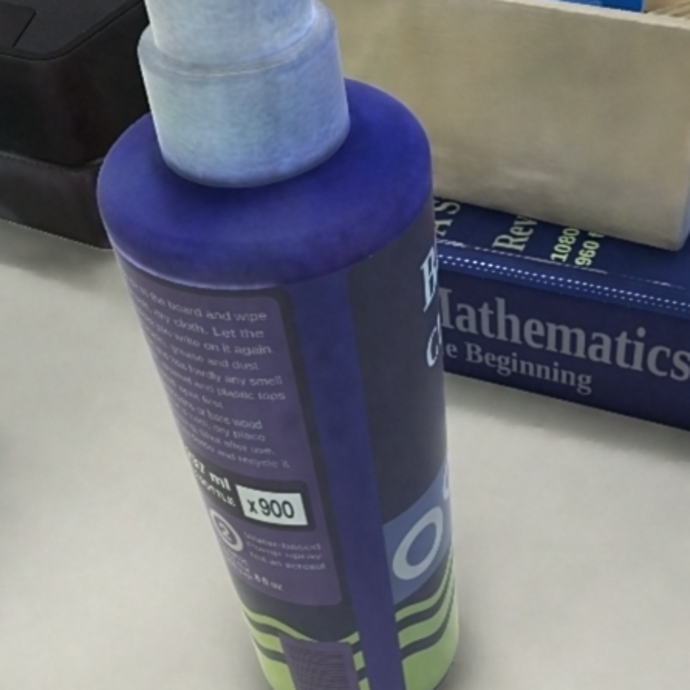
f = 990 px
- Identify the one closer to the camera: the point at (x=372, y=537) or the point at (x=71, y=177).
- The point at (x=372, y=537)
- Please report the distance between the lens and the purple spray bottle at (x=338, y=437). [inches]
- 6.4 inches
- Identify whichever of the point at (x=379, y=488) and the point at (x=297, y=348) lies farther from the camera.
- The point at (x=379, y=488)
